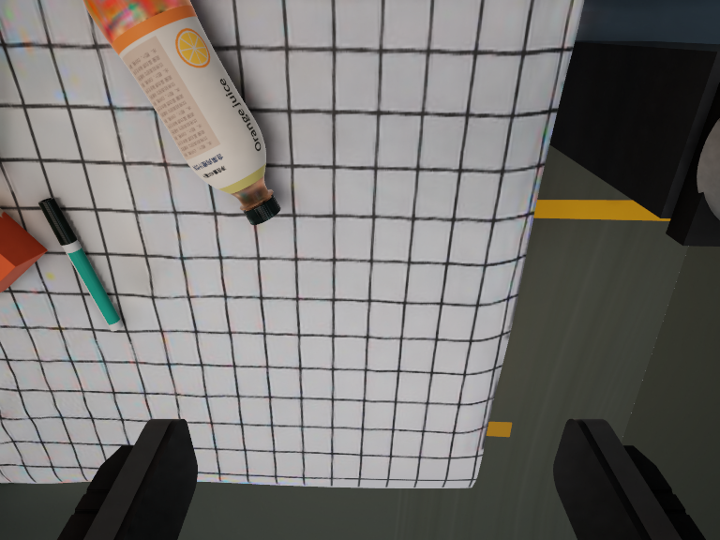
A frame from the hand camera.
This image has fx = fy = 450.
The distance between the camera and the orange juice bottle seen at (201, 85) comes out to thirty-two centimetres.
The estimated depth of the marker seen at (88, 278) from the camera is forty-five centimetres.
Of the point at (245, 19) and the point at (581, 484), the lower depth value goes to the point at (581, 484).
A straight line from the orange juice bottle seen at (201, 85) to the point at (245, 19) would be seven centimetres long.
The depth at the point at (444, 417) is fifty-four centimetres.
From the viewpoint of this photo, the point at (365, 62) is thirty-six centimetres away.
